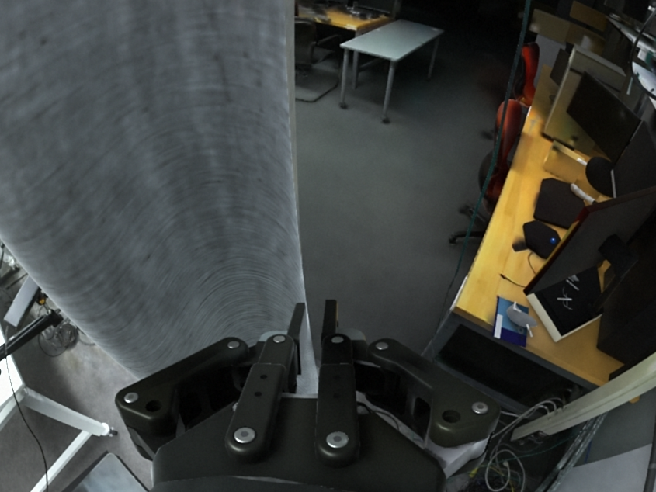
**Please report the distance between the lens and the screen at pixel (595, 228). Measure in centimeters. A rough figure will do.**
about 76 centimeters

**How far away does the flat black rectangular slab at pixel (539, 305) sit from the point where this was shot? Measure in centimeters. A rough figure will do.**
about 114 centimeters

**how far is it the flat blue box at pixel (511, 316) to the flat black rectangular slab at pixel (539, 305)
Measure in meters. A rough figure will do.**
about 0.14 meters

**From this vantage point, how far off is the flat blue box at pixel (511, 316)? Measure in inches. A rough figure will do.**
about 44 inches

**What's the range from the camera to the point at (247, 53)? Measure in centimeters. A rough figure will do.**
about 12 centimeters

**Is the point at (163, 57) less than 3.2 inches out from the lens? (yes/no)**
no

